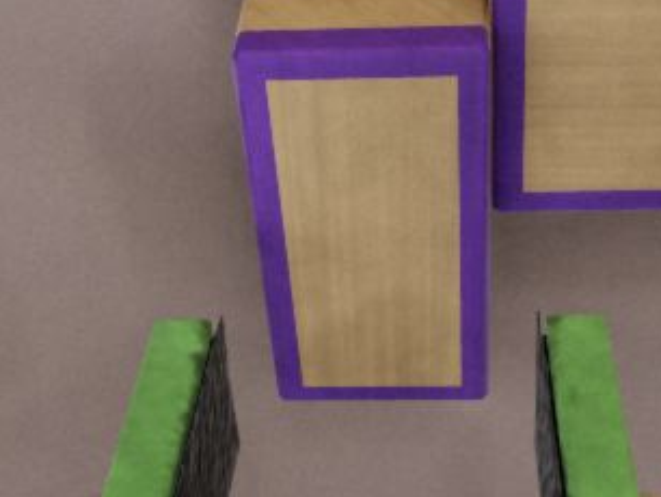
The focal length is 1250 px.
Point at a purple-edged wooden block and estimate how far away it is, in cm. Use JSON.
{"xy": [409, 191], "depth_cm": 16.2}
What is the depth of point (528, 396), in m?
0.230
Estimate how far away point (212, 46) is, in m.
0.195
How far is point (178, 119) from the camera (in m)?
0.202
